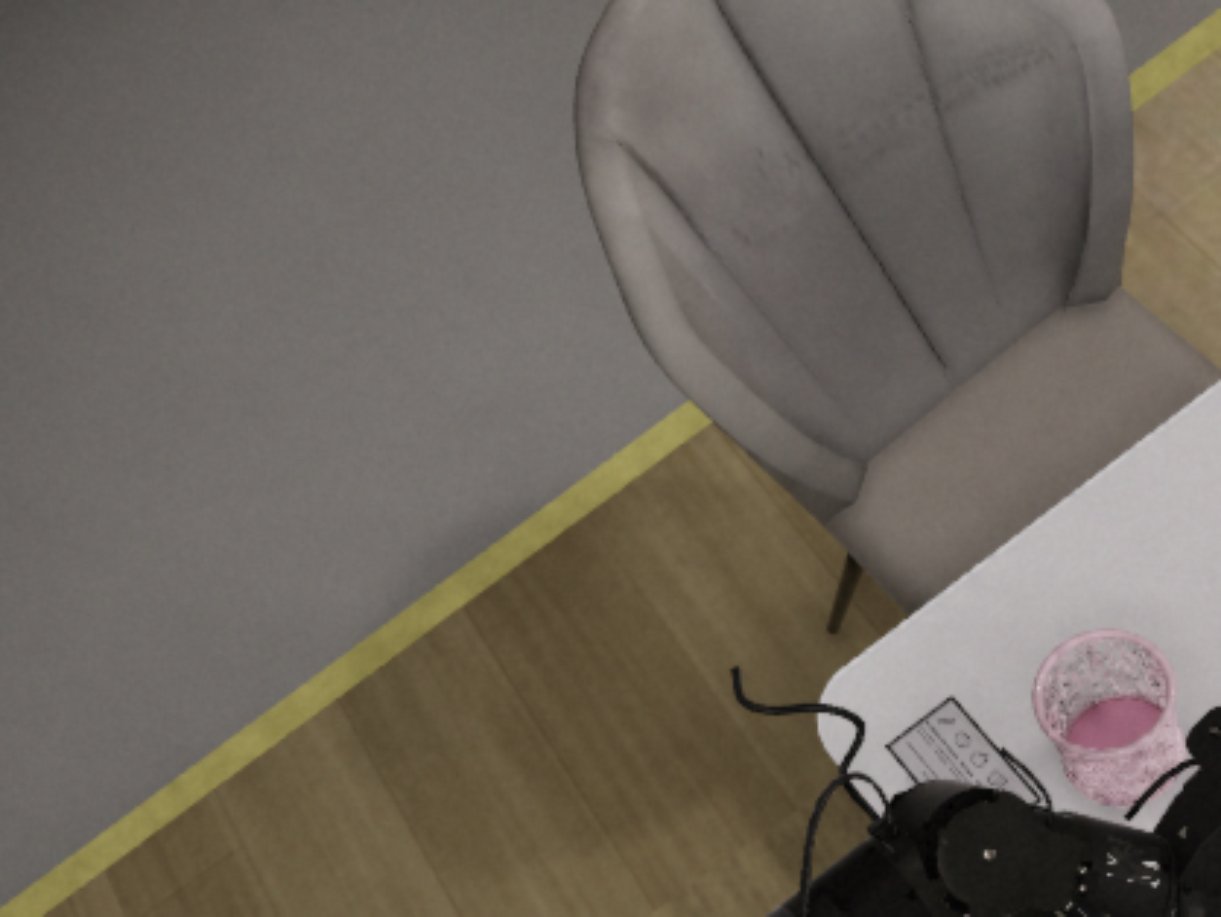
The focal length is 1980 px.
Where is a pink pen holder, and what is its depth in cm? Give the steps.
Position in the image: (1091, 754)
Edge pixels: (1057, 745), (1176, 679)
Apparent size = √((1176 - 1057)² + (745 - 679)²) = 136 px
True size ≈ 8.2 cm
Distance = focal length · true size / apparent size = 1980 · 8.2 / 136 = 119.4 cm
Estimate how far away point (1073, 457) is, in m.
1.736
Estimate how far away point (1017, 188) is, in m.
1.718
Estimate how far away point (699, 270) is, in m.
1.615
